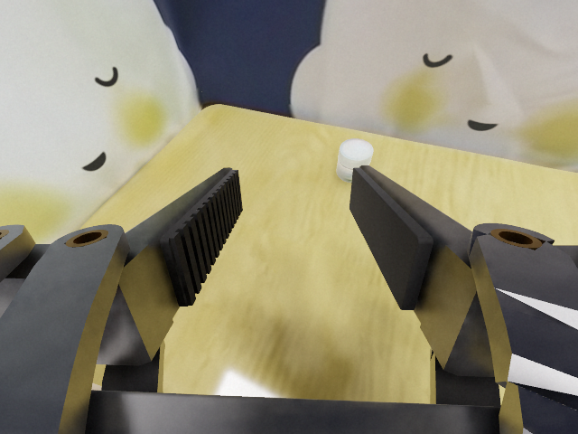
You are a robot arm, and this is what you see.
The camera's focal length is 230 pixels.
the point at (256,195) camera range (mm) = 252
the point at (408,357) depth estimate (mm) = 164
nearest to cam (the point at (438,194)|the point at (433,389)) = point at (433,389)
direct distance the point at (256,195)–the point at (438,194) (mm) = 187
the point at (396,143)-the point at (334,250) closer to camera = point at (334,250)
